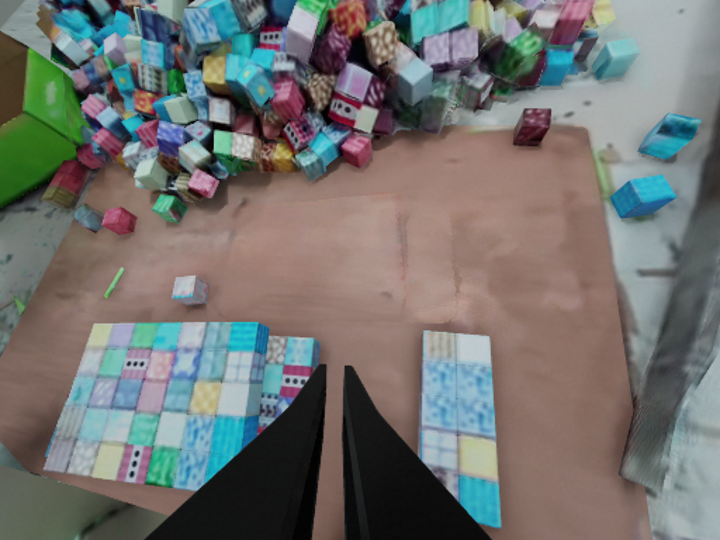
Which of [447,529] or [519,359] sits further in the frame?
[519,359]

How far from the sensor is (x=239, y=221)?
26.4 cm

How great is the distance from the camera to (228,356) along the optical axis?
168 millimetres

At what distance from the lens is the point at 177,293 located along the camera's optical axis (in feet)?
0.705

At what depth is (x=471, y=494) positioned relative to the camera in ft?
0.480

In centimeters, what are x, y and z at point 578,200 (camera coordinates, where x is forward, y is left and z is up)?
(23.4, -16.6, 5.3)

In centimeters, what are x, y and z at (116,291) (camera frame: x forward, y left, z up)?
(24.6, 25.1, -2.3)

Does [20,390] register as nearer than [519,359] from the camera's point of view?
No

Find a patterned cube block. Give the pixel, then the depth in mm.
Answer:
(141,416), 157 mm

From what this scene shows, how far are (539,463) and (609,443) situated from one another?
4.1 centimetres

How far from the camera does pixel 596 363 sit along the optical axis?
7.33 inches

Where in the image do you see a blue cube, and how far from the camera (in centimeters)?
[561,61], 27.2 centimeters

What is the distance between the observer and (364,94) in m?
0.244

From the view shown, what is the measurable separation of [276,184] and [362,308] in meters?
0.162

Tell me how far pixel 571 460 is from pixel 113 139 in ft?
1.613

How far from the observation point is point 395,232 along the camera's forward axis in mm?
240

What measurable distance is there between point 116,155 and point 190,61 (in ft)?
0.507

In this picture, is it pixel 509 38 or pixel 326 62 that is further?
pixel 509 38

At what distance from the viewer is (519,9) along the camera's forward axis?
0.271 m
